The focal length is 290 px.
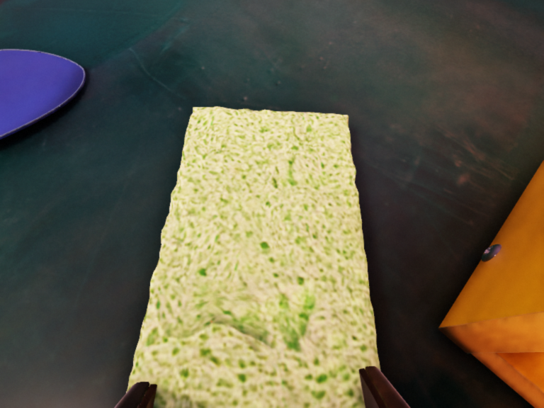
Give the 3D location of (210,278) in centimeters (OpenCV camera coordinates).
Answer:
(-2.0, 2.3, 9.2)

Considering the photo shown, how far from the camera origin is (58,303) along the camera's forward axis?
106 mm

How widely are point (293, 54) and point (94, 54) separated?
11.7 cm

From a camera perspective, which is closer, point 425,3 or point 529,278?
point 529,278

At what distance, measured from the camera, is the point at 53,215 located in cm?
12.2

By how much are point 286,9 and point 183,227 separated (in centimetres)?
17.7

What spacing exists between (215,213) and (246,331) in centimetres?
4.0

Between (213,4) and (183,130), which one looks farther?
(213,4)

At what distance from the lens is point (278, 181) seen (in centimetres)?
11.0

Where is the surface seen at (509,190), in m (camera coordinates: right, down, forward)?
(0.112, -0.006, 0.138)

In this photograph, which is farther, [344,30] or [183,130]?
[344,30]

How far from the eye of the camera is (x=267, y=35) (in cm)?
18.5

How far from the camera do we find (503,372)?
95 mm

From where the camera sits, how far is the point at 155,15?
0.190 metres

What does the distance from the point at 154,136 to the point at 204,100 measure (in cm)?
3.3

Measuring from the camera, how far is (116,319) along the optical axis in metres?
0.104

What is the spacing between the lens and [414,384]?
0.325ft
